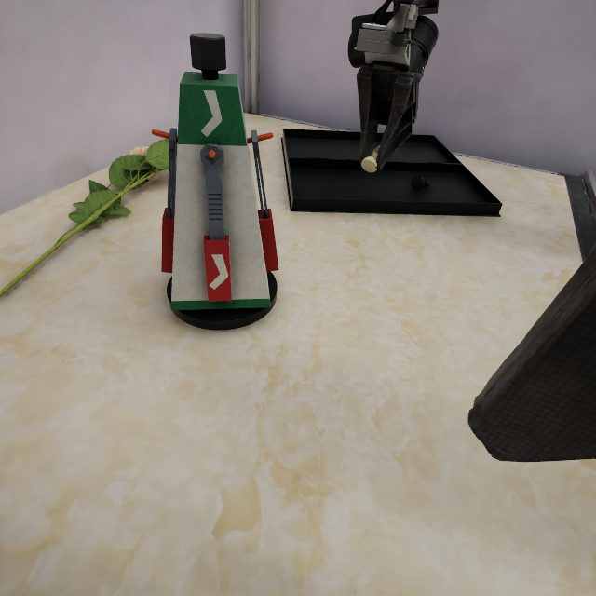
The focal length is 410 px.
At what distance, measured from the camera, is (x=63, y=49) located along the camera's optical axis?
543mm

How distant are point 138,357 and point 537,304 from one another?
1.374 feet

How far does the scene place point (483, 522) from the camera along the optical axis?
0.27 meters

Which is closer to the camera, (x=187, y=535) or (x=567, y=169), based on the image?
(x=187, y=535)

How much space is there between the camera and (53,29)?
0.52m

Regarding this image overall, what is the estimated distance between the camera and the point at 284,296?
17.23 inches

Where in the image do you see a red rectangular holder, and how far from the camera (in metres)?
[217, 291], 0.360 metres

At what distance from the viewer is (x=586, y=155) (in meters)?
0.79

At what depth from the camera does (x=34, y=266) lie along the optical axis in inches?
17.18

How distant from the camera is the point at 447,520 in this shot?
0.27 m

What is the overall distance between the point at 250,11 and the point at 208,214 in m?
0.77

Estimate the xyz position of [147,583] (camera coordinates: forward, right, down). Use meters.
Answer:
(0.231, -0.085, 0.161)

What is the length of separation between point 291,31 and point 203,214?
0.74 m

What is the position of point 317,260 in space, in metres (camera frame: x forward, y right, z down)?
(0.495, 0.023, -0.045)

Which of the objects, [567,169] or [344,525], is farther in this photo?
[567,169]

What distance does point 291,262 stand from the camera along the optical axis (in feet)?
1.60

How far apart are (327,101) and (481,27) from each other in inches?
12.88

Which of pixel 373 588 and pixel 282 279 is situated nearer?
pixel 373 588
